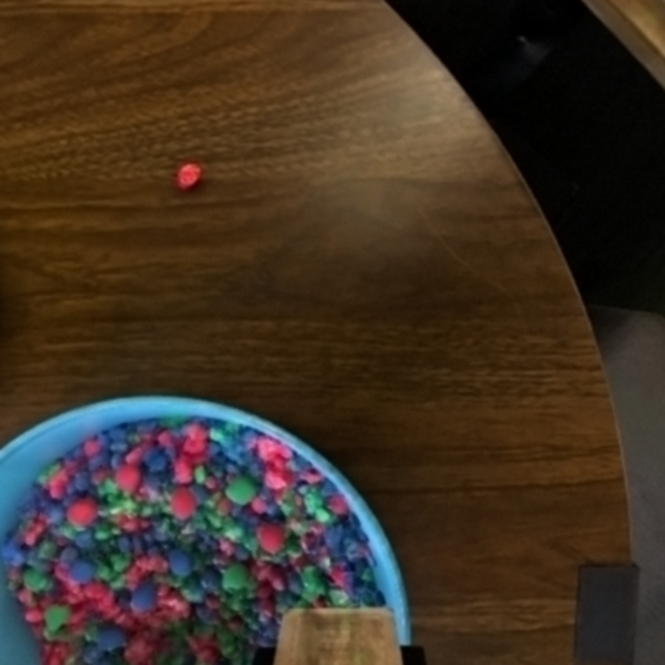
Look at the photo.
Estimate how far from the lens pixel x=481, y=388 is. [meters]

Roughly 0.230 m

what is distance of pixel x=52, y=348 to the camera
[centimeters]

Roughly 23.9 cm

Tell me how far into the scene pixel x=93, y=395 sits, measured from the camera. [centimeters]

Roughly 24.1 cm

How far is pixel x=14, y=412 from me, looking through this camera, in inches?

Roughly 9.6 in

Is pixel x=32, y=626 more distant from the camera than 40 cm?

No

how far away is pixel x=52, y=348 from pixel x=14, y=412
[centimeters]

Roughly 3.7 cm

